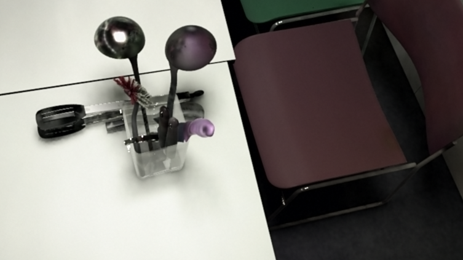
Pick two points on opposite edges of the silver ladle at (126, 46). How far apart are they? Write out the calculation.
Physical size ≈ 7.0 cm
Opposite edges: (116, 58), (142, 29)
Size in pixels = √((142 - 116)² + (58 - 29)²) = 39 px
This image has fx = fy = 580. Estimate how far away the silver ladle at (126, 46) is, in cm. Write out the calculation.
Depth = focal length × physical size / size in pixels = 580 × 7.0 / 39 = 104.1 cm
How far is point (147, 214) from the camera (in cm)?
112.2
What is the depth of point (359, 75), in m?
1.606
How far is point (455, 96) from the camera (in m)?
1.332
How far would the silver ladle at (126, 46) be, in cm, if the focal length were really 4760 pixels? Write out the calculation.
Depth = focal length × physical size / size in pixels = 4760 × 7.0 / 39 = 854.4 cm
